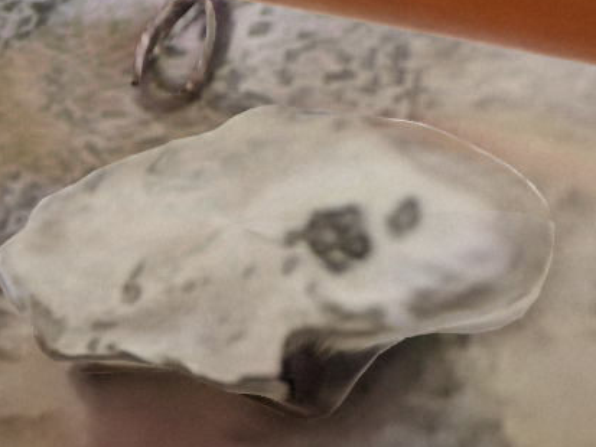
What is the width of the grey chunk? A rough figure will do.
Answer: Approximately 5 in.
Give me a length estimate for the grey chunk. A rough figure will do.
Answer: Approximately 8 in.
